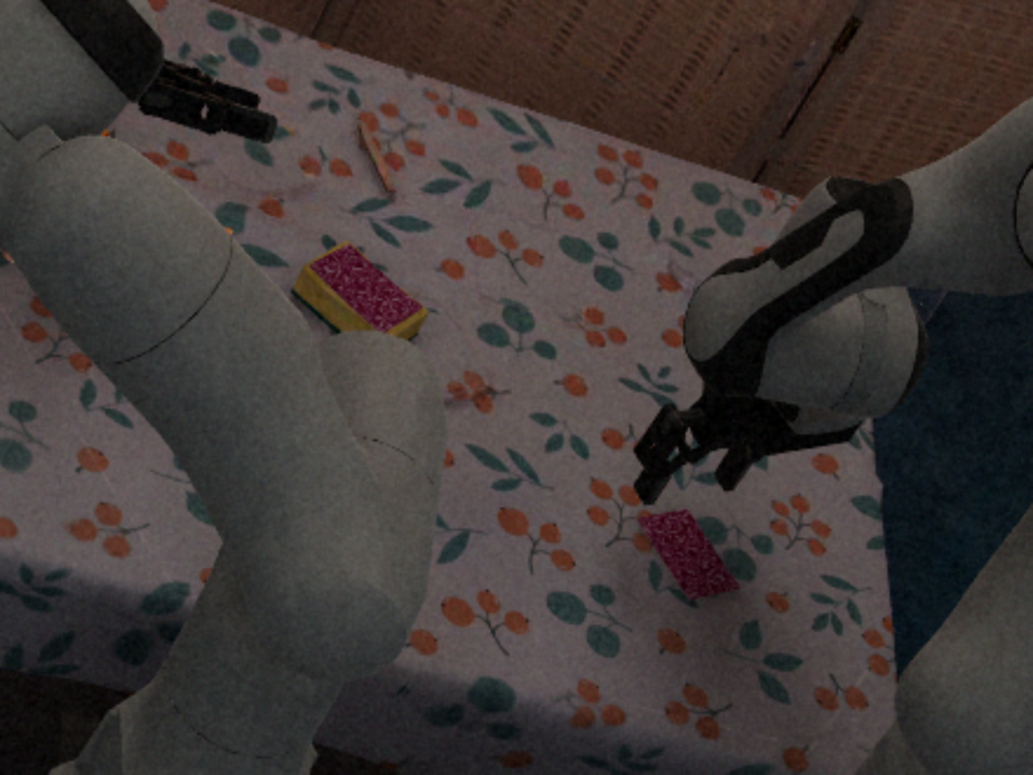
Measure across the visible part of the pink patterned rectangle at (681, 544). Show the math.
Actual span ≈ 8.4 cm
Edge pixels: (661, 514), (714, 594)
Span in the image = sqrt((714 - 661)^2 + (594 - 514)^2) = 96 px
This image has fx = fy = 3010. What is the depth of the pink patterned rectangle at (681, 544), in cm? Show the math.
Distance from the camera = focal length * actual span / span in the image = 3010 * 8.4 / 96 = 263.4 cm
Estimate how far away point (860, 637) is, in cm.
251.4
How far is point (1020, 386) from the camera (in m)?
2.87
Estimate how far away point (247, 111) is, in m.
2.26
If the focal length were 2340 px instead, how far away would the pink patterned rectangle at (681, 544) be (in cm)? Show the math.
Distance from the camera = focal length * actual span / span in the image = 2340 * 8.4 / 96 = 204.8 cm
